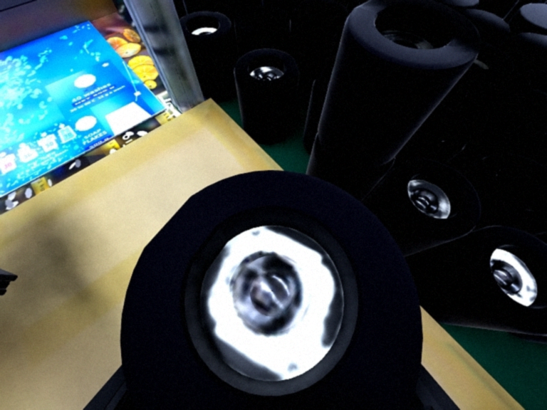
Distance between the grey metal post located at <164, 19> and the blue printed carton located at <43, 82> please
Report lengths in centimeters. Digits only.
30
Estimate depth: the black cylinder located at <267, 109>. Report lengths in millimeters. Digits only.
295
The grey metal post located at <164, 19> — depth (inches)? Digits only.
10
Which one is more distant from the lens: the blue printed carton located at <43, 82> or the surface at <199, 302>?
blue printed carton located at <43, 82>
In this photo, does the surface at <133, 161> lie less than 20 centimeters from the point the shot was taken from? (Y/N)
N
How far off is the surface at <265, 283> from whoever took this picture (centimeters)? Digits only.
8
